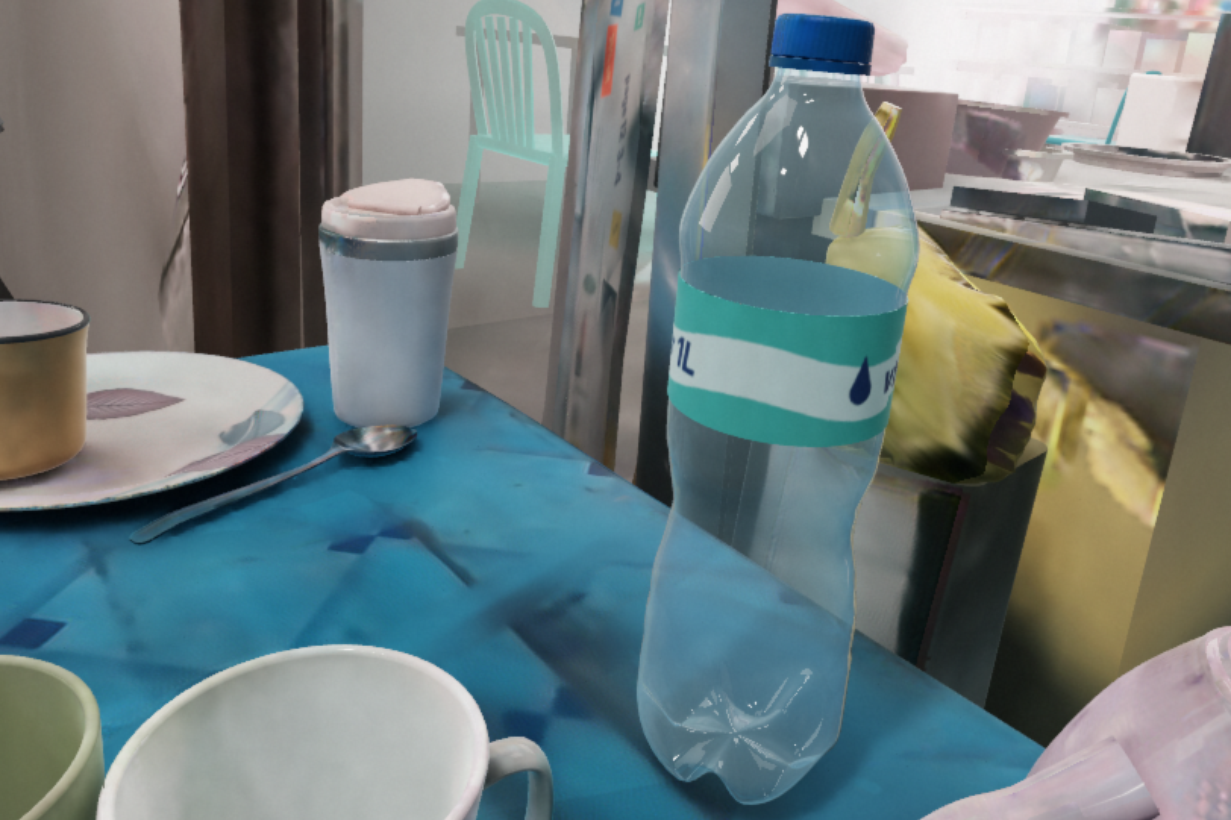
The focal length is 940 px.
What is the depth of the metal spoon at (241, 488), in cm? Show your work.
Real size: about 16.5 cm
Edges: (148, 523), (408, 427)
Size in pixels = sqrt((408 - 148)^2 + (523 - 427)^2) = 277 px
Depth = focal length * real size / size in pixels = 940 * 16.5 / 277 = 56.0 cm
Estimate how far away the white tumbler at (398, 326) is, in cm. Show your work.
Real size: about 7.6 cm
Edges: (327, 325), (446, 328)
Size in pixels = sqrt((446 - 327)^2 + (328 - 325)^2) = 119 px
Depth = focal length * real size / size in pixels = 940 * 7.6 / 119 = 60.0 cm
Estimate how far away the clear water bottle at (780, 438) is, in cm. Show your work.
Real size: about 24.7 cm
Edges: (747, 804), (815, 71)
Size in pixels = sqrt((815 - 747)^2 + (804 - 71)^2) = 736 px
Depth = focal length * real size / size in pixels = 940 * 24.7 / 736 = 31.5 cm
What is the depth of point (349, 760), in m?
0.275
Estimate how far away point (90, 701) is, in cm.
23.3
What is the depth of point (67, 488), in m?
0.507
